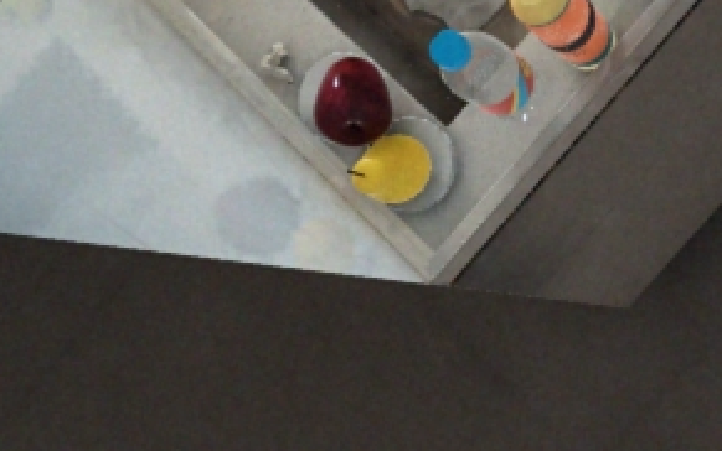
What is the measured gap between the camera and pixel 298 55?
1329 millimetres

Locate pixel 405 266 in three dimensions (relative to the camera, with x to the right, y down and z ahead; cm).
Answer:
(4.0, 3.6, 120.2)

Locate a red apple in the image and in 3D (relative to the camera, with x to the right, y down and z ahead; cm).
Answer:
[351, 115], at (-0.9, -9.9, 121.0)

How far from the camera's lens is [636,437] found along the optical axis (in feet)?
6.526

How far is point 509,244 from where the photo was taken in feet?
4.261

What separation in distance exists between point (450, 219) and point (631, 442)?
0.870 meters

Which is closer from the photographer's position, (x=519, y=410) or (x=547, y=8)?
(x=547, y=8)

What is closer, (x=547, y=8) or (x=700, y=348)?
(x=547, y=8)

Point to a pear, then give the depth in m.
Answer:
(398, 159), 1.211 m

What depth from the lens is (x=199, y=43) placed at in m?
1.322

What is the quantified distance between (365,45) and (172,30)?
0.190 meters

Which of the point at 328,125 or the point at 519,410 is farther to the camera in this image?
the point at 519,410

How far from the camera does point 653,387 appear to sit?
1.985 m

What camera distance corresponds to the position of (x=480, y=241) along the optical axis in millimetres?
1223

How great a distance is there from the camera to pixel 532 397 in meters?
2.057

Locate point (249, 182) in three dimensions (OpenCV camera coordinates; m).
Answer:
(-0.086, -0.034, 1.060)

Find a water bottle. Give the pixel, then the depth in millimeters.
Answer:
(509,100), 1146 millimeters

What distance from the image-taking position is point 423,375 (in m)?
2.129

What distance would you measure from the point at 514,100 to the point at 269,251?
31.3 centimetres

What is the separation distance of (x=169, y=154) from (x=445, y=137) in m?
0.355
